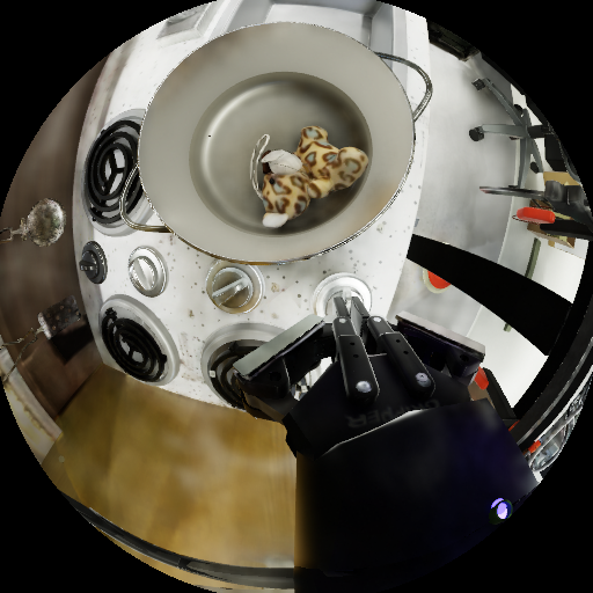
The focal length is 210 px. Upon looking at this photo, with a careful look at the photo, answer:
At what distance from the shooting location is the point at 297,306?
0.185 meters

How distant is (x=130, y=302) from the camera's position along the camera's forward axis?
17.9 cm

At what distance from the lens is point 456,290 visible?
774 mm

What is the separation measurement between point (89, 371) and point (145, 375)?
12.0 centimetres

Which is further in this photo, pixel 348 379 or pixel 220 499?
pixel 220 499

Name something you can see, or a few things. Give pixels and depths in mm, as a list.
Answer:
- leopard print doll [312, 174]: 101 mm
- chair [475, 138]: 469 mm
- stove knob [92, 269]: 155 mm

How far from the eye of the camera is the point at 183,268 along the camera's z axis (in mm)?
172

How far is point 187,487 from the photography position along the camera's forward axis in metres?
0.133

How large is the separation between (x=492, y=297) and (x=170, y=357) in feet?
1.552

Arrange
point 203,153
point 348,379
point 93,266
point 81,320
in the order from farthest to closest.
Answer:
1. point 81,320
2. point 93,266
3. point 203,153
4. point 348,379

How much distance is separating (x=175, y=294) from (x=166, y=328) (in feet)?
0.154

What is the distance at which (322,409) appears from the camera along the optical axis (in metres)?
0.068

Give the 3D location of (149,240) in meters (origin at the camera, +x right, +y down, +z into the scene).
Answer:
(-0.138, -0.053, 0.161)

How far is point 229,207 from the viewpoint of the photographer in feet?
0.436

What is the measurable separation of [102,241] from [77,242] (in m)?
0.063

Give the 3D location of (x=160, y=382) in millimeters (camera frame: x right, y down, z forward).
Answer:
(-178, 113, 221)

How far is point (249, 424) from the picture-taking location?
23.1cm

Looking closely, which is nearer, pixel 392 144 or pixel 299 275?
pixel 392 144
